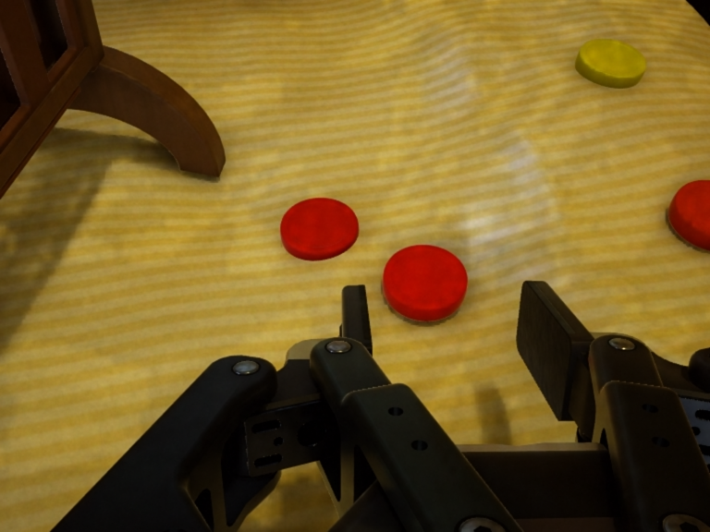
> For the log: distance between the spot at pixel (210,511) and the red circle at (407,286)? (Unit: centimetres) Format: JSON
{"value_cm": 13.6}
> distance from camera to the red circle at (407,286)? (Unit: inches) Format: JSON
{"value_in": 8.9}
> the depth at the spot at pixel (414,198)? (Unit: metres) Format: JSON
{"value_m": 0.258}
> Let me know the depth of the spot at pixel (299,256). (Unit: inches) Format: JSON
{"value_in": 9.4}
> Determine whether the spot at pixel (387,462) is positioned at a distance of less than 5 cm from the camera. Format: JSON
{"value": false}
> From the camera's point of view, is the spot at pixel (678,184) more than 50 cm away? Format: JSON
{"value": false}
